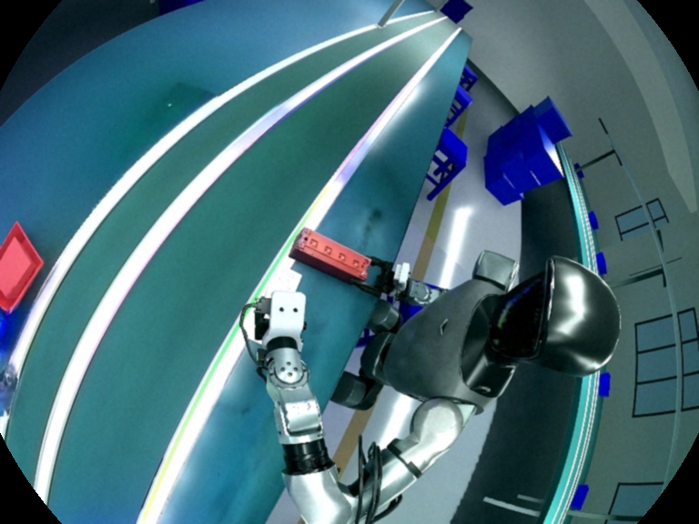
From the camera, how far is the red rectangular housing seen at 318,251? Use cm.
57.4 centimeters, roughly.
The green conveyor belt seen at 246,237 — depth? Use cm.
I'd say 57.5 centimeters.
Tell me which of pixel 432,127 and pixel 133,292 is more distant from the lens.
My answer is pixel 432,127.
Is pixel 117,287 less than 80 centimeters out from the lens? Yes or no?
yes
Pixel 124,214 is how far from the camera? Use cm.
That's 44.5 centimeters.
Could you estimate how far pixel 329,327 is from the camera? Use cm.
Roughly 60.9 centimeters.
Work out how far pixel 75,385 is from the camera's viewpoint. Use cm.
That's 29.8 centimeters.
